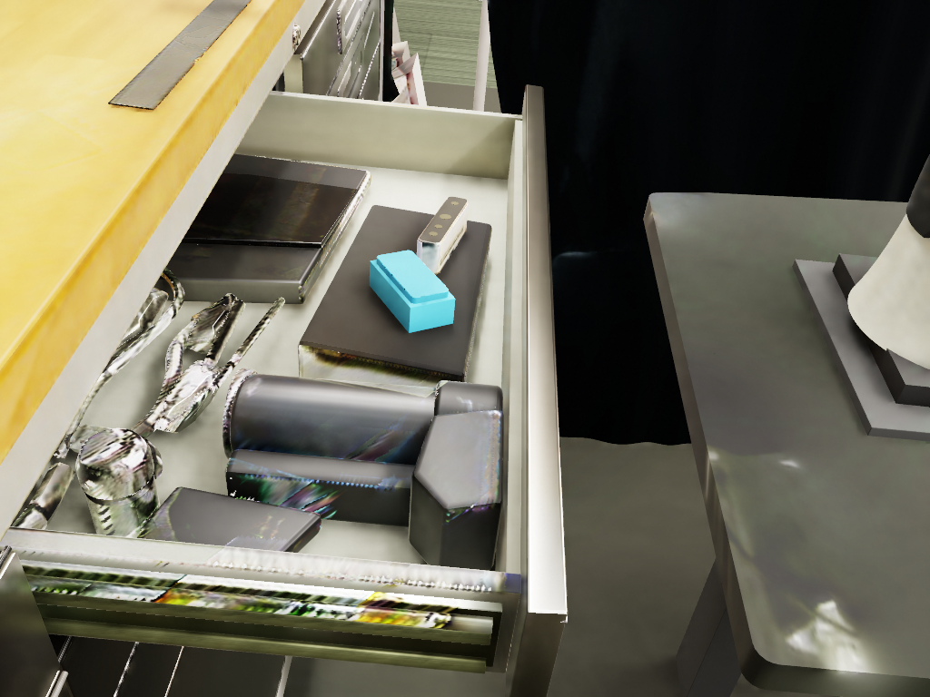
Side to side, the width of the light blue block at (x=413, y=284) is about 3.8 cm.
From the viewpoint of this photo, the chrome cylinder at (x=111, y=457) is 42.7 cm away.
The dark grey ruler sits 54.5 cm from the camera.
